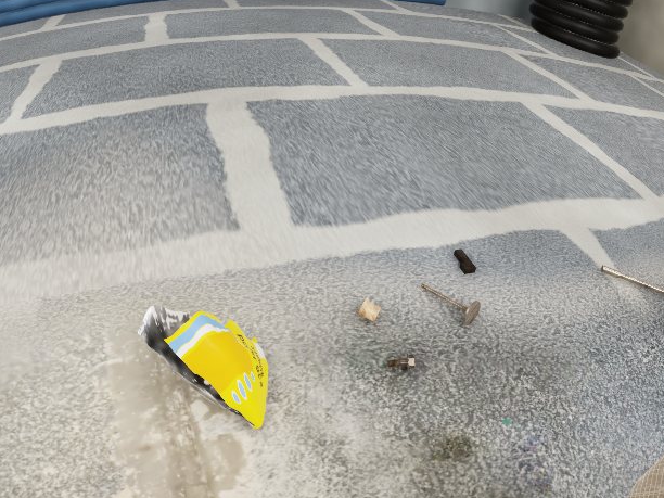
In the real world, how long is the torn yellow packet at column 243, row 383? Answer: 14.4 cm.
